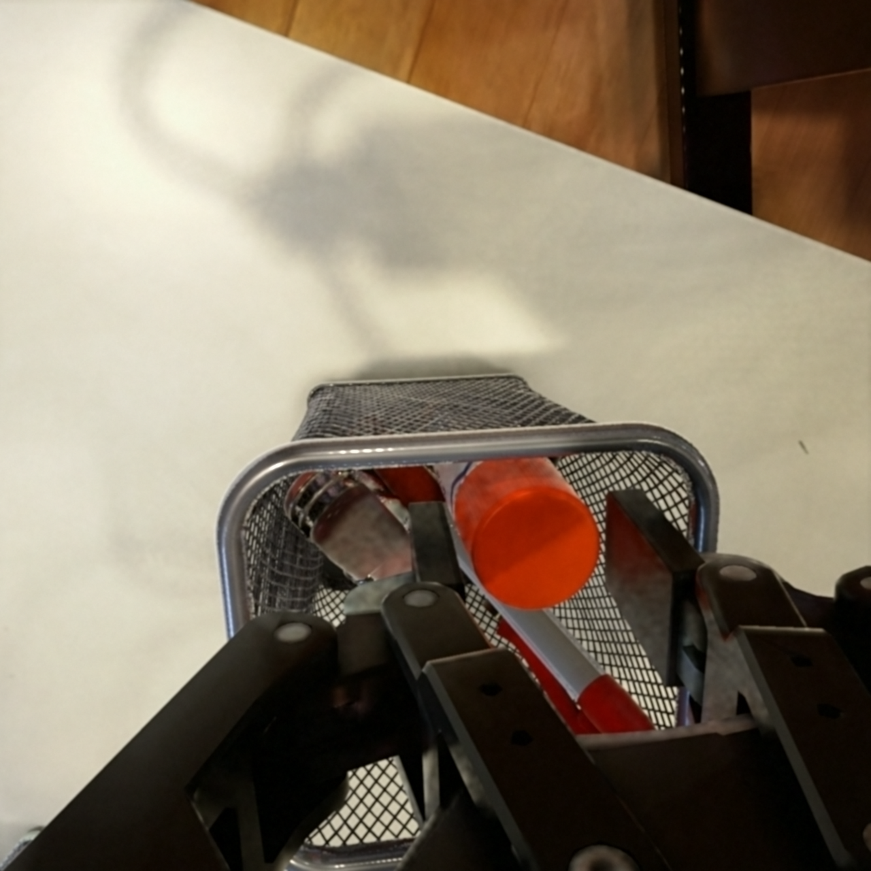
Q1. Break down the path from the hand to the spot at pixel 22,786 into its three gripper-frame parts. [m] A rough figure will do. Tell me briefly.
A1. Estimate: 0.15 metres left, 0.13 metres down and 0.10 metres forward.

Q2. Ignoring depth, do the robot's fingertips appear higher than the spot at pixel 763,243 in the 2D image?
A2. No.

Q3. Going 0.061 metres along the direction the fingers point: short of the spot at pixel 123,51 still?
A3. Yes

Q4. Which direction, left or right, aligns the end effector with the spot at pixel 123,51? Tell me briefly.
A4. Left.

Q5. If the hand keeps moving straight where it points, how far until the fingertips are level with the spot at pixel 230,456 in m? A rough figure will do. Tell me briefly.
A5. Around 0.10 metres forward.

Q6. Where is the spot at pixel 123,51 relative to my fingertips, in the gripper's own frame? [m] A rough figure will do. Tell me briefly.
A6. Go 0.09 metres left, 0.10 metres up and 0.10 metres forward.

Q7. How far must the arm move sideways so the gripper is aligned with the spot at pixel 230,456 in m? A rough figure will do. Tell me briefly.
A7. It comes to 0.07 metres left.

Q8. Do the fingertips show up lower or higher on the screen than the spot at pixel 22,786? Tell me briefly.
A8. In the shot, the fingertips appear higher than the spot at pixel 22,786.

